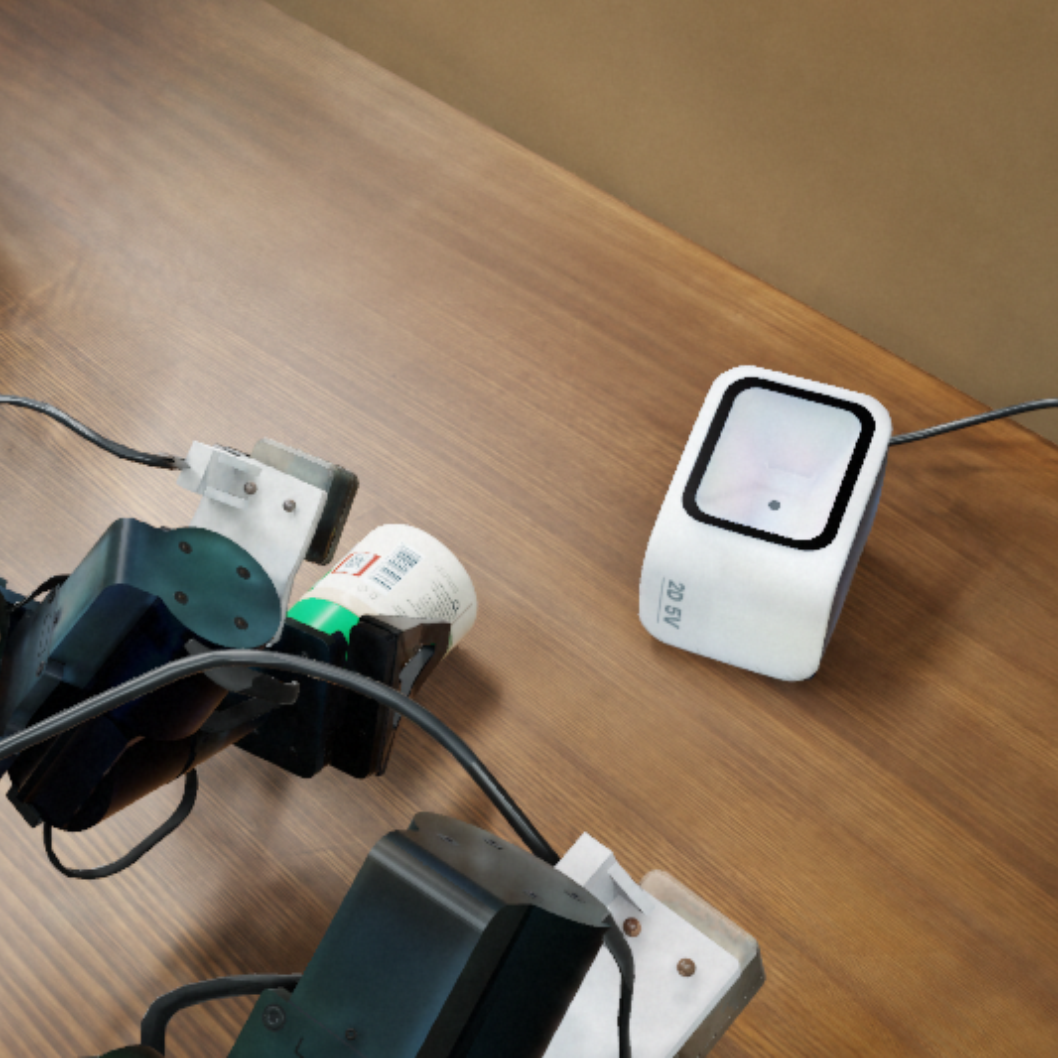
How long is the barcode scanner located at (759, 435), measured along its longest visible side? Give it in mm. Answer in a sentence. Along its longest axis, the barcode scanner located at (759, 435) measures 140 mm.
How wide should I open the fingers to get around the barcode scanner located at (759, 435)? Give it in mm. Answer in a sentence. Measured across, the barcode scanner located at (759, 435) comes to 93 mm.
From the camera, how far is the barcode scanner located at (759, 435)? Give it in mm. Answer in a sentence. The distance from the camera to the barcode scanner located at (759, 435) comes out to 1061 mm.
